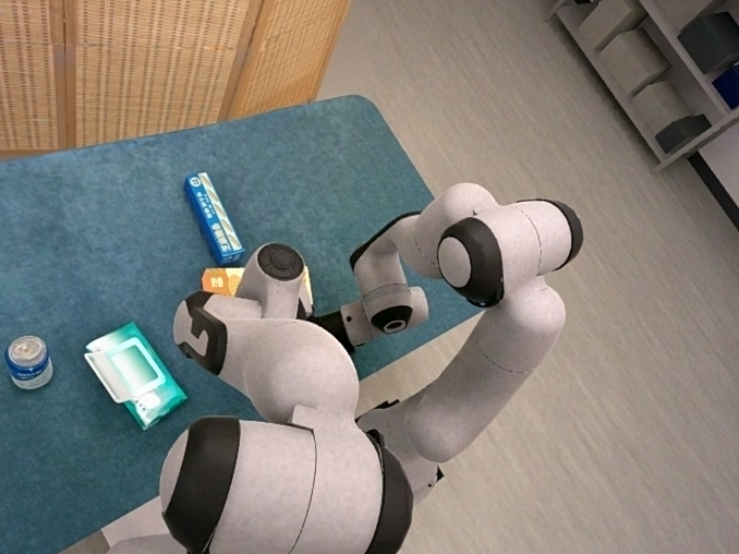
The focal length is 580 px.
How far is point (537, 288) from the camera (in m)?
0.782
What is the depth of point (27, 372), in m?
0.968
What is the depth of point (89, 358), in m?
1.026
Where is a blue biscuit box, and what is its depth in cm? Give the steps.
Position in the image: (220, 235)
Edges: (192, 175), (233, 261)
Size in pixels = √((233 − 192)² + (261 − 175)²) = 95 px
True size ≈ 21.3 cm
Distance = focal length × true size ÷ size in pixels = 580 × 21.3 ÷ 95 = 130.0 cm
